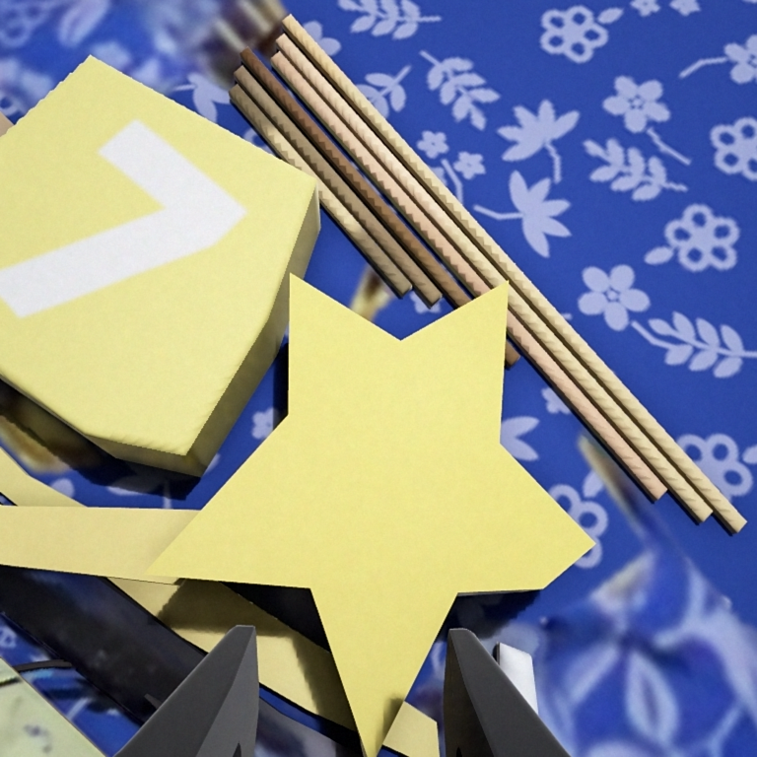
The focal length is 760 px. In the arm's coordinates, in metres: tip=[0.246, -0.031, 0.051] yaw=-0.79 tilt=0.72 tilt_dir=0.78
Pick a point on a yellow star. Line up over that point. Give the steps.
Yellow star: pixel (401, 432)
Where the gripper would land: (353, 652)
Offset right in the picture ≈ 0.008 m
Offset up in the picture ≈ 0.040 m
Picture right, in the arm's axes = (cos(yaw), sin(yaw)) = (cos(-0.79), sin(-0.79)) = (0.704, -0.710)
Picture up, in the arm's axes = (-sin(yaw), cos(yaw)) = (0.710, 0.704)
Move = offset right × picture right + offset up × picture up = 0.008 × (0.704, -0.710) + 0.040 × (0.710, 0.704) = (0.034, 0.022) m
Target = tip + move = (0.246, -0.031) + (0.034, 0.022) = (0.280, -0.009) m
Distance to move = √(0.034² + 0.022²) = 0.040 m
Lined up before the move (within 0.02 m)? 0.040 ≥ 0.02, so no
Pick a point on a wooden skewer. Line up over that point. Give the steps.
Wooden skewer: pixel (319, 56)
Where the gripper would land: (353, 652)
Offset right in the picture ≈ -0.013 m
Offset up in the picture ≈ 0.151 m
Picture right, in the arm's axes = (cos(yaw), sin(yaw)) = (cos(-0.79), sin(-0.79)) = (0.704, -0.710)
Picture up, in the arm's axes = (-sin(yaw), cos(yaw)) = (0.710, 0.704)
Move = offset right × picture right + offset up × picture up = -0.013 × (0.704, -0.710) + 0.151 × (0.710, 0.704) = (0.098, 0.116) m
Target = tip + move = (0.246, -0.031) + (0.098, 0.116) = (0.344, 0.085) m
Distance to move = √(0.098² + 0.116²) = 0.152 m
Lined up before the move (within 0.02 m)? 0.152 ≥ 0.02, so no
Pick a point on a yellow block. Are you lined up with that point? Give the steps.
Yellow block: pixel (173, 257)
Where the gripper would land: (353, 652)
Offset right in the picture ≈ -0.041 m
Offset up in the picture ≈ 0.080 m
Picture right, in the arm's axes = (cos(yaw), sin(yaw)) = (cos(-0.79), sin(-0.79)) = (0.704, -0.710)
Picture up, in the arm's axes = (-sin(yaw), cos(yaw)) = (0.710, 0.704)
Move = offset right × picture right + offset up × picture up = -0.041 × (0.704, -0.710) + 0.080 × (0.710, 0.704) = (0.028, 0.085) m
Target = tip + move = (0.246, -0.031) + (0.028, 0.085) = (0.274, 0.054) m
Distance to move = √(0.028² + 0.085²) = 0.089 m
Lined up (within 0.02 m)? 0.089 ≥ 0.02, so no
